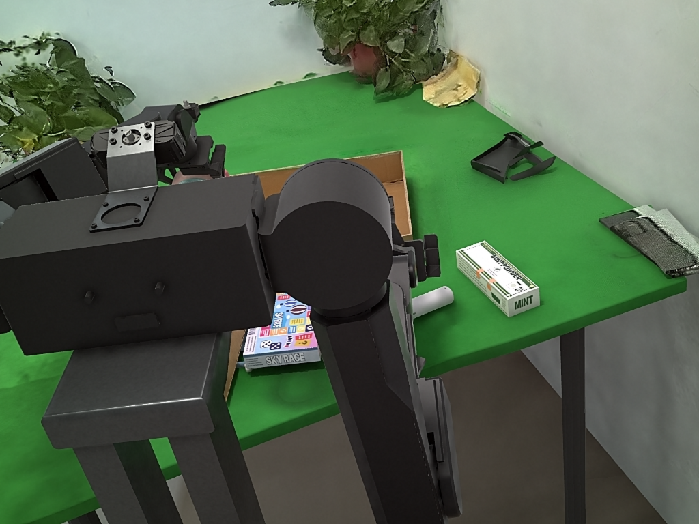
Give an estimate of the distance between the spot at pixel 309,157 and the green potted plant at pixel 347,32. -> 1.3 feet
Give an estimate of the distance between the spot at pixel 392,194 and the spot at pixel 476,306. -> 1.4 feet
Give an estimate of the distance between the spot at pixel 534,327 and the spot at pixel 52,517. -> 2.5 feet
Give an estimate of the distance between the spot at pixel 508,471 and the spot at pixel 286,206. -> 5.0 feet
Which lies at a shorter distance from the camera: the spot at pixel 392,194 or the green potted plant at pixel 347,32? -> the spot at pixel 392,194
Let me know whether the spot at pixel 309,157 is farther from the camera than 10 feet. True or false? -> false
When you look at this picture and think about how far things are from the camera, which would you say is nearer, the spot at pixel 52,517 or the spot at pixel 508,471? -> the spot at pixel 52,517
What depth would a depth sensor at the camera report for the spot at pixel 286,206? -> 2.6 feet
